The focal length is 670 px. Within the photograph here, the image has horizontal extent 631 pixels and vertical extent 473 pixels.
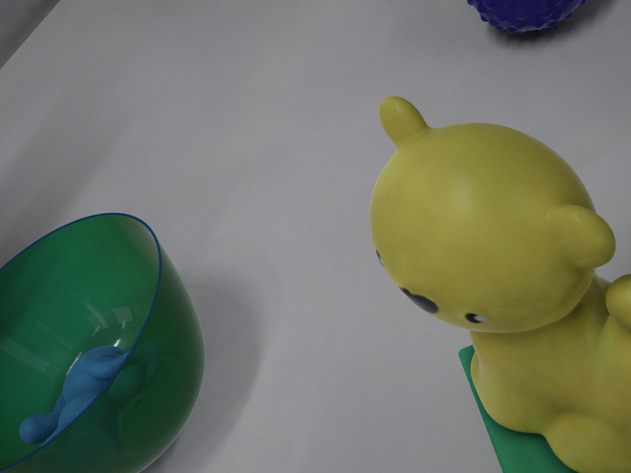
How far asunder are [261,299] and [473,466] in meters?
0.166

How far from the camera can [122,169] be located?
1.904 ft

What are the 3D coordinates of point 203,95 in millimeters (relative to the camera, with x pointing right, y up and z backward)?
(-100, 127, -598)

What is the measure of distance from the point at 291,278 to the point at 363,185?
7.6cm

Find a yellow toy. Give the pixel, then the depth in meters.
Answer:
(504, 254), 0.116 meters

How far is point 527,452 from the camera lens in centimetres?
16.1

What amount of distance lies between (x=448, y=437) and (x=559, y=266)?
190 millimetres

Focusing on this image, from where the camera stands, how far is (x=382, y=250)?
0.441 ft

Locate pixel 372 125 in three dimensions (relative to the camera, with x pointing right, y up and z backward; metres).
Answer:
(0.039, 0.076, -0.454)

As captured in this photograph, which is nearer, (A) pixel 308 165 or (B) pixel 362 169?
(B) pixel 362 169

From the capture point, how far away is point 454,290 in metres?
0.123

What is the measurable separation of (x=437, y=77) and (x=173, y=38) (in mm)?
365

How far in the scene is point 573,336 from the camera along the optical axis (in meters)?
0.134

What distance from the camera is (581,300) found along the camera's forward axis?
132mm

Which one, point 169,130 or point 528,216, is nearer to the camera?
point 528,216

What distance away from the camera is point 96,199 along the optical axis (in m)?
0.568

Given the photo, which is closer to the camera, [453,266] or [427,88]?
[453,266]

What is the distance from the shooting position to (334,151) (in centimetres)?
45.5
